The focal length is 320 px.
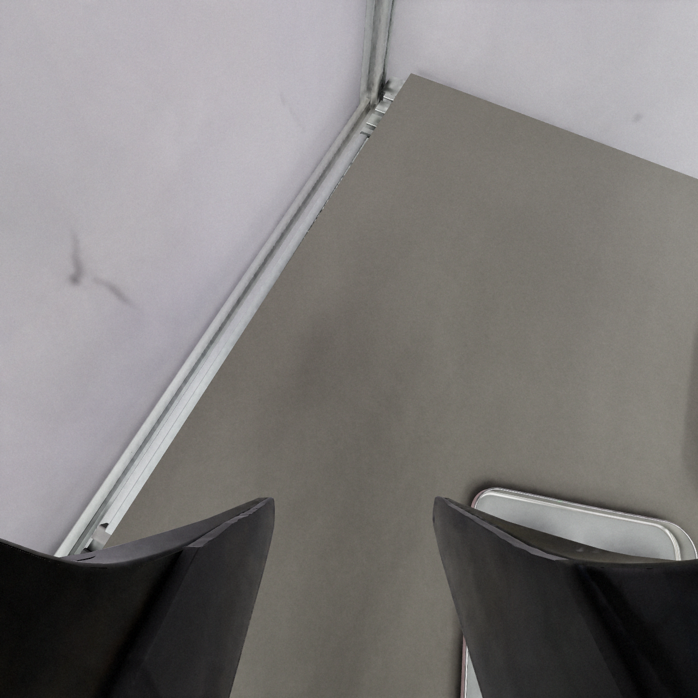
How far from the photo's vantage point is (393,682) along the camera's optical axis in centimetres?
23.9

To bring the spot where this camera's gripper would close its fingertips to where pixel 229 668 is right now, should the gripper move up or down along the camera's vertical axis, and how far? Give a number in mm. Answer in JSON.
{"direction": "down", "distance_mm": 25}

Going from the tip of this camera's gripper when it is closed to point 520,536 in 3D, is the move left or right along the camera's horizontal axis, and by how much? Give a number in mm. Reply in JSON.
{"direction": "right", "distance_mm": 34}

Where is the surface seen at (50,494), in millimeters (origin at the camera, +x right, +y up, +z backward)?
(-248, -121, -270)

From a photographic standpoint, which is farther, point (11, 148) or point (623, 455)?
point (623, 455)

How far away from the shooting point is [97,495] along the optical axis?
0.991 feet

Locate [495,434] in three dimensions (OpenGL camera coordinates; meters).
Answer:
(0.136, -0.079, -0.303)

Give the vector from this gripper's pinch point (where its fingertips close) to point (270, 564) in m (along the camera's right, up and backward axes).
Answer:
(-0.065, -0.120, -0.143)

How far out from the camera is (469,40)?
16.06 inches

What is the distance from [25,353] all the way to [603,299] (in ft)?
1.670

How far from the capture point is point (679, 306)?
35.9cm

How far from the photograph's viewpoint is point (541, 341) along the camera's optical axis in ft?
1.104

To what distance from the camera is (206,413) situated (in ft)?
0.970

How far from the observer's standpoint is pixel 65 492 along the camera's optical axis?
284mm

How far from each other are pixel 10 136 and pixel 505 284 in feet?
1.280

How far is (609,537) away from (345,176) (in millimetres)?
451

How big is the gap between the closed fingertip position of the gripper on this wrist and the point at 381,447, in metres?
0.183

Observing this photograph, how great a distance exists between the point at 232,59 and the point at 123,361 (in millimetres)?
258

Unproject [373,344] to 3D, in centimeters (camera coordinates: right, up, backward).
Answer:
(2.5, 0.5, -32.6)

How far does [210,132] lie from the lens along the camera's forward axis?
261 mm

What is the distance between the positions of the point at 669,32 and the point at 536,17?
13.2 cm

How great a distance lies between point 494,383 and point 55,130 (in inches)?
14.26

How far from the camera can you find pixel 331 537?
0.268 meters

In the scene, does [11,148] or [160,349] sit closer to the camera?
[11,148]

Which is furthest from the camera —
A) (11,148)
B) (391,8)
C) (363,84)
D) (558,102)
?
(363,84)

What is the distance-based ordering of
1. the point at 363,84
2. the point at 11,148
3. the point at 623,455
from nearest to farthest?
1. the point at 11,148
2. the point at 623,455
3. the point at 363,84

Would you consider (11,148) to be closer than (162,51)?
Yes
